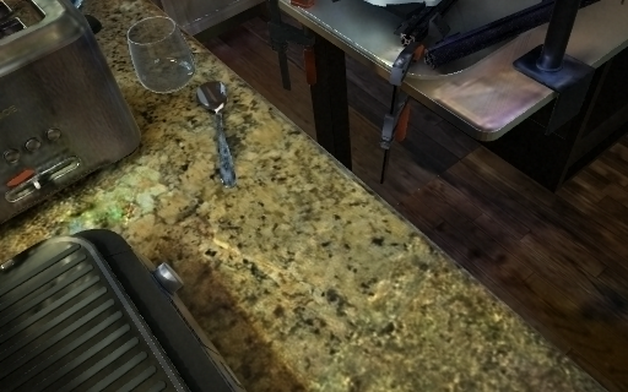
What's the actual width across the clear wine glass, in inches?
3.1 inches
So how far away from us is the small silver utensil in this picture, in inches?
29.3 inches
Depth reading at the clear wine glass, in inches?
28.4 inches
